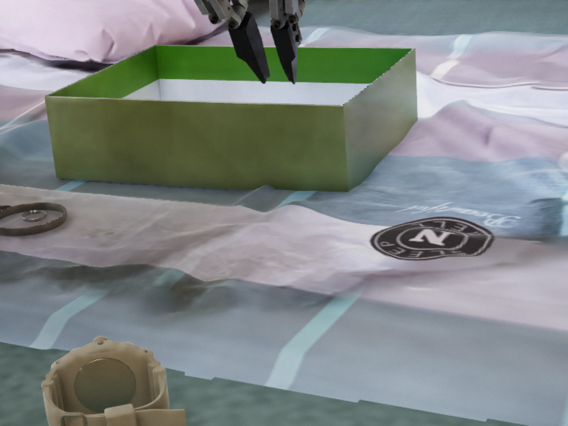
From the lens, the silver bangle at [4, 231] is about eighty-six centimetres away.
The spot at pixel [304, 163] lies at roughly eighty-nine centimetres from the camera.
As far as I can tell, the open green box at [165, 92] is one hundred fifteen centimetres from the camera.
In the comparison between the spot at pixel [335, 100] and the spot at pixel [15, 12], the closer to the camera is the spot at pixel [335, 100].
Looking through the camera, the spot at pixel [303, 262] is about seventy-six centimetres away.
Of the spot at pixel [404, 114] and the spot at pixel [73, 15], the one sitting further away is the spot at pixel [73, 15].
The distance between the lens and the spot at pixel [402, 100] is one hundred one centimetres.
A string stretched from the silver bangle at [4, 231] to the open green box at [165, 92] would measure thirty-three centimetres.
